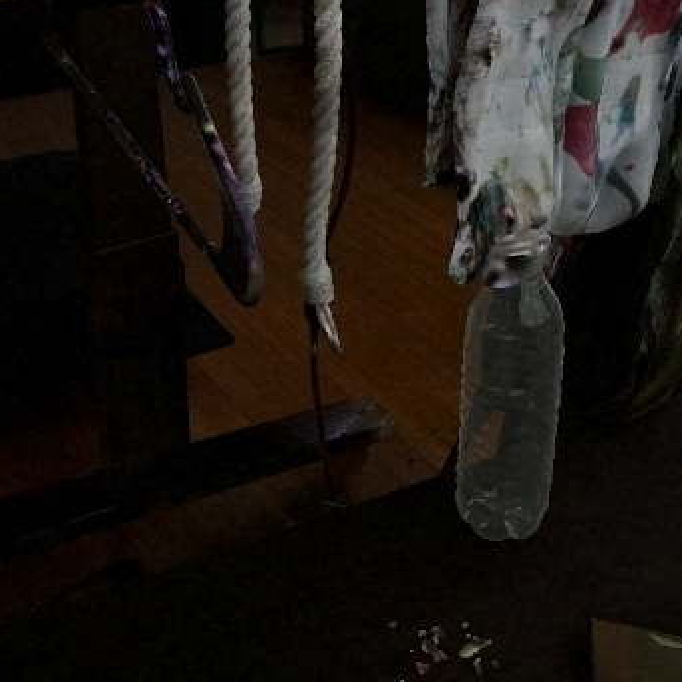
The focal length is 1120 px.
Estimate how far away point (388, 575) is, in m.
0.69
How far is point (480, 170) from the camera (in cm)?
67.8
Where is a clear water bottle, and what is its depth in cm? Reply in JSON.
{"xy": [521, 352], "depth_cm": 64.0}
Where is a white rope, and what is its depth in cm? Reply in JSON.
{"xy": [327, 10], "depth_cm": 54.8}
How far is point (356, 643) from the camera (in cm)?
63.9
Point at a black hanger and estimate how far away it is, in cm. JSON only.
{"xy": [237, 249], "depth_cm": 48.6}
